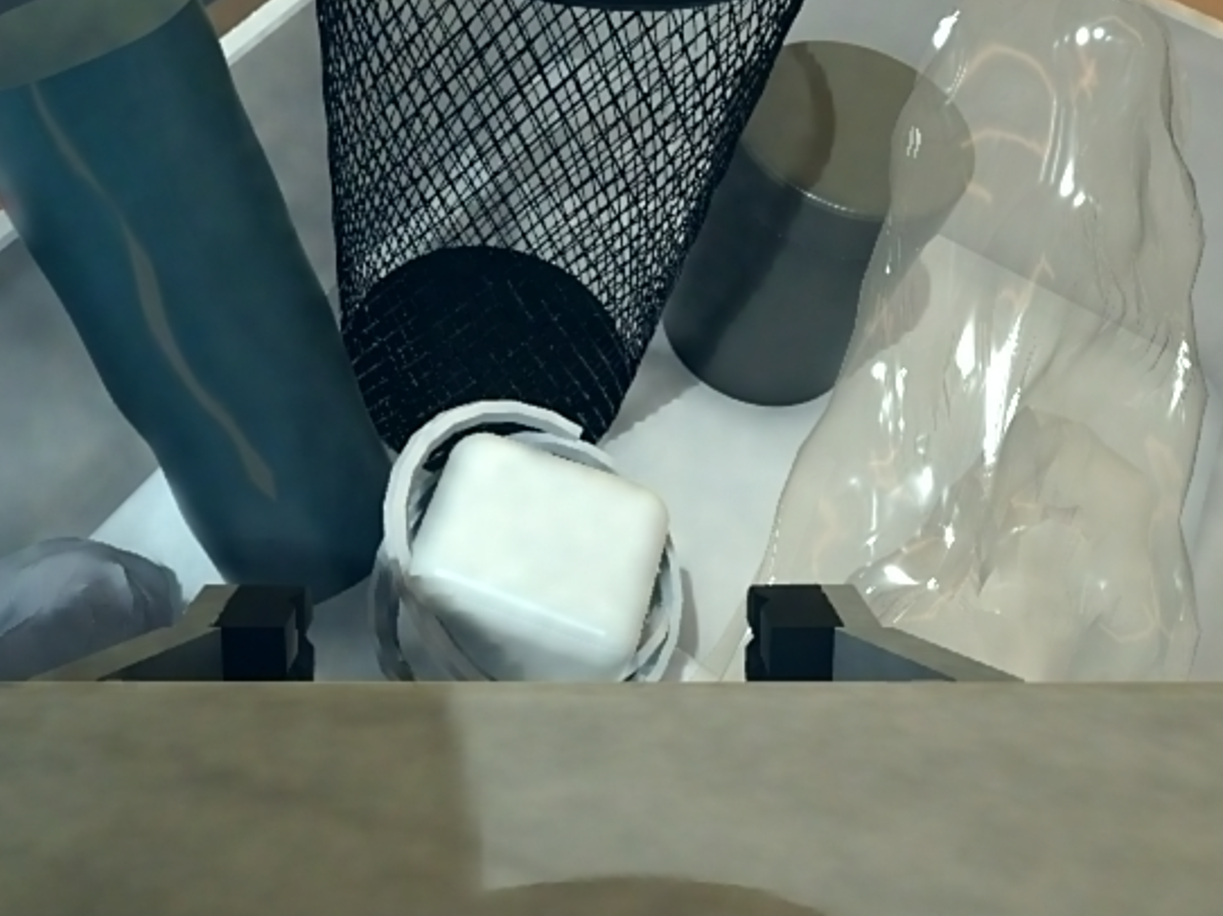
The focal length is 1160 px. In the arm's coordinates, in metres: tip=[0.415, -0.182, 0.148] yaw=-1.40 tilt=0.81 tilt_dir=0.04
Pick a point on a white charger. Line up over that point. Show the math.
White charger: at (567, 578)
Spot straight below the gripper: (491, 741)
Error right in the picture ≈ 0.006 m
Error up in the picture ≈ 0.009 m
Picture right, in the arm's axes = (cos(yaw), sin(yaw)) = (cos(-1.40), sin(-1.40)) = (0.170, -0.985)
Picture up, in the arm's axes = (-sin(yaw), cos(yaw)) = (0.985, 0.170)
Move = error right × picture right + error up × picture up = 0.006 × (0.170, -0.985) + 0.009 × (0.985, 0.170) = (0.010, -0.004) m
Goal = tip + move = (0.415, -0.182) + (0.010, -0.004) = (0.425, -0.186) m
Distance to move = √(0.010² + (-0.004)²) = 0.011 m
Lined up already (within 0.02 m)? 0.011 < 0.02, so yes
